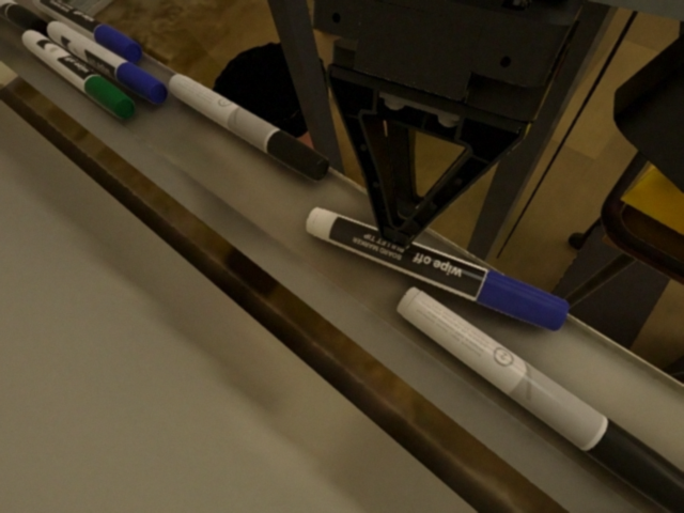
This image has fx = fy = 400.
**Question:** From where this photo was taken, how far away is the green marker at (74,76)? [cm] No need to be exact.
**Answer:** 30 cm.

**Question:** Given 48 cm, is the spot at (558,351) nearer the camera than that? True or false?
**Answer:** True.

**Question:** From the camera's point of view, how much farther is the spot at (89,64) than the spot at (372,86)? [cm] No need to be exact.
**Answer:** 20 cm.

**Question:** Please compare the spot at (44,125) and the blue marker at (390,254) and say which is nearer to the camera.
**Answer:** The blue marker at (390,254).

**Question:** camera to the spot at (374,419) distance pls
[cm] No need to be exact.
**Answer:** 94 cm.

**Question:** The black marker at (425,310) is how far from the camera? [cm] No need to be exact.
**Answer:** 20 cm.

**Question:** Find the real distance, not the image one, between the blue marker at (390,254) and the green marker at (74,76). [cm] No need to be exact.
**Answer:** 28 cm.

